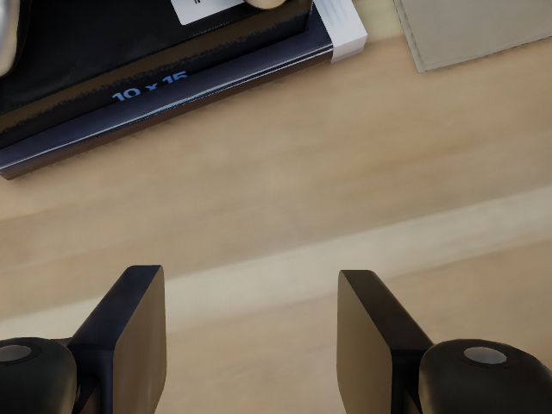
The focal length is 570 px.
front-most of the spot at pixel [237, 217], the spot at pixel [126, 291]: the spot at pixel [126, 291]
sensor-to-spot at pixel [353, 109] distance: 31 cm
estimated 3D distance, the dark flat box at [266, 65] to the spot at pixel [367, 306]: 24 cm
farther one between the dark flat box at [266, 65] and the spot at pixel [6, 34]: the dark flat box at [266, 65]
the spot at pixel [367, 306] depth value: 8 cm
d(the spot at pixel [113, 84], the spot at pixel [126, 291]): 21 cm
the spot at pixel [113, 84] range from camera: 27 cm
